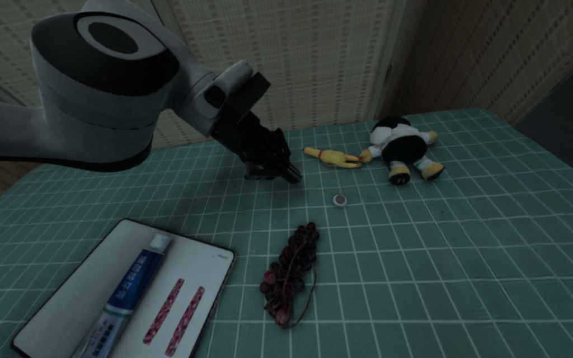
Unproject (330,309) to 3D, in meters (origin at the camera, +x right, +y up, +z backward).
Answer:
(0.066, -0.194, -0.263)

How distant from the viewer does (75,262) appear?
14.03 inches

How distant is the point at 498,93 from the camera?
1.669 feet

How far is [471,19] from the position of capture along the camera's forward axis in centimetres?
37.4

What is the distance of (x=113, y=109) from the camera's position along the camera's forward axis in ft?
0.554

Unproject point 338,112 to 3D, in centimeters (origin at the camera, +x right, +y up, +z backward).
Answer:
(15.6, 20.0, -53.1)

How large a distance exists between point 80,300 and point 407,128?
0.707 metres

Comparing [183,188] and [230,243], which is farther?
[183,188]

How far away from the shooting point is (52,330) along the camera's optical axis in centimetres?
28.1

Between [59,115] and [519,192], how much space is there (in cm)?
69.4

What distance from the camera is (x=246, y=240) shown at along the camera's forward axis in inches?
13.53

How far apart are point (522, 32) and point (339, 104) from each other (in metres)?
0.406

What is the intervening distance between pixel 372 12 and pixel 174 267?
63.2cm

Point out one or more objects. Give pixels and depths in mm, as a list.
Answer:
- yellow rubber chicken (331, 159): 416 mm

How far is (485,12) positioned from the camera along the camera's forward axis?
36.6cm

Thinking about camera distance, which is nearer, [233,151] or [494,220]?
[233,151]

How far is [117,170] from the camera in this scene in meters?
0.242

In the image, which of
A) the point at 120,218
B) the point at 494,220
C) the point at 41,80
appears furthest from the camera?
the point at 120,218
